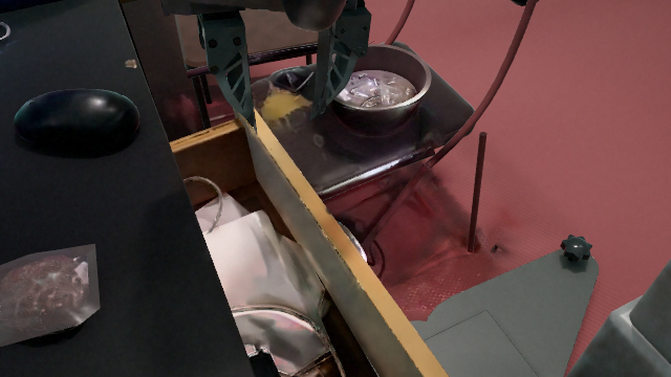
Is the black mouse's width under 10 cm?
Yes
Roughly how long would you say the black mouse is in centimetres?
9.7 cm
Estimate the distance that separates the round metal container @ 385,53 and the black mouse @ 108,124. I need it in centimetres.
74.4 cm
